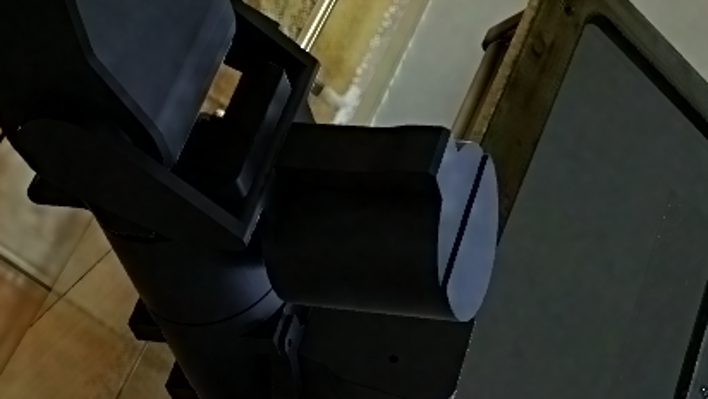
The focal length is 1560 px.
What's the distance to point x=378, y=289 from the camera position? Tell me briefly.
Answer:
I'd estimate 0.481 meters.
Point x=306, y=153 — depth? Tell me briefly.
Answer:
Somewhere near 0.479 meters.
Between point x=317, y=329 and point x=684, y=67, which is further from where the shot was taken? Tell me briefly.
Answer:
Point x=684, y=67.
From this vantage point, how far off is point x=397, y=233? Tell me briefly.
Answer:
Point x=397, y=233 sits about 0.471 meters away.
What is the depth value of point x=85, y=362? Tell me briefly.
Answer:
I'd estimate 1.168 meters.
